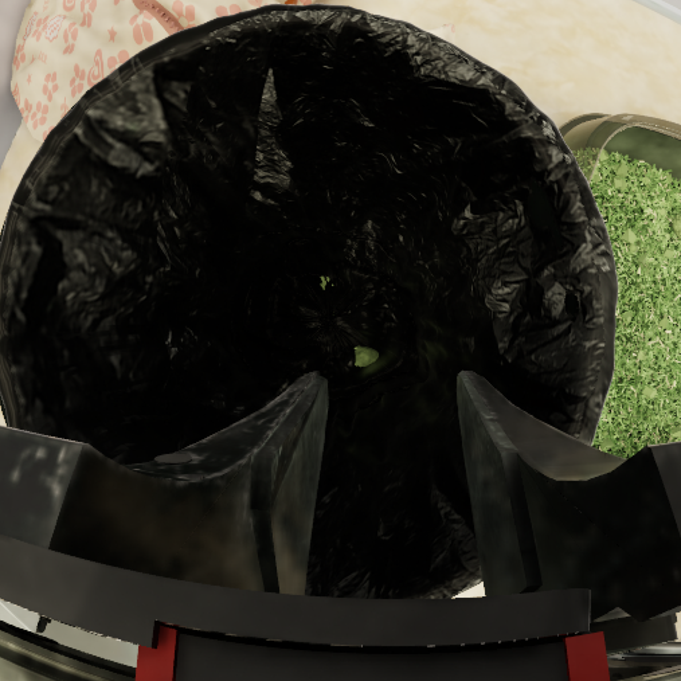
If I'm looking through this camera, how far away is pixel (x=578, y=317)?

6.5 inches.

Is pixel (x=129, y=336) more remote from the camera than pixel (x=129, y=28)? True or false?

False.

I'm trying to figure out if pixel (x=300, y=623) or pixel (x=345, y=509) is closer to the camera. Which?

Pixel (x=300, y=623).

